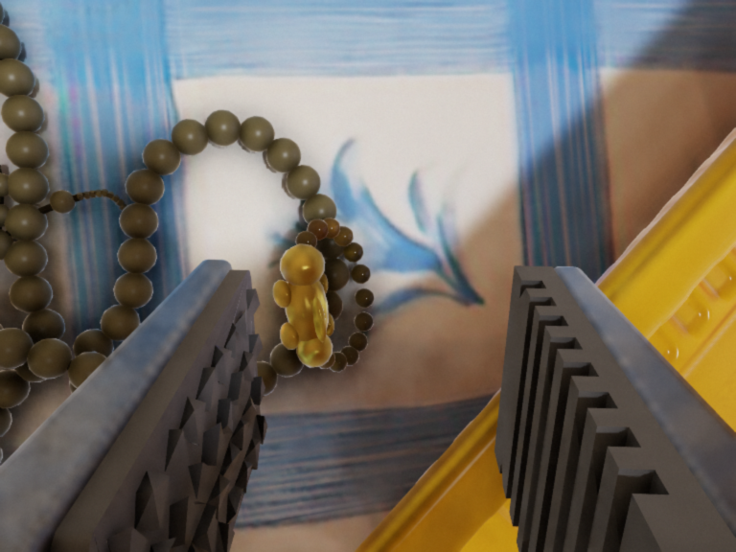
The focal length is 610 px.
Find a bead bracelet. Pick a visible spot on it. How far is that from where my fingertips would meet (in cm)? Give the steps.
Where the fingertips would meet: pixel (387, 361), depth: about 6.9 cm
Bead bracelet: pixel (293, 296), depth: about 13.9 cm
Ahead = object depth - fingertip depth = 13.9 - 6.9 = 7.0 cm
Right of the fingertips: about -1.9 cm
Down from the fingertips: about -0.5 cm
Distance = sqrt(ahead^2 + right^2 + down^2) = sqrt(7.0^2 + (-1.9)^2 + (-0.5)^2) = 7.3 cm
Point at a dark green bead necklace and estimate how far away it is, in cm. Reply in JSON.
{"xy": [21, 259], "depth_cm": 13.5}
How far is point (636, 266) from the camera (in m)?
0.103
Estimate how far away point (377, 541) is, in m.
0.095
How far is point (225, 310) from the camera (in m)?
0.056
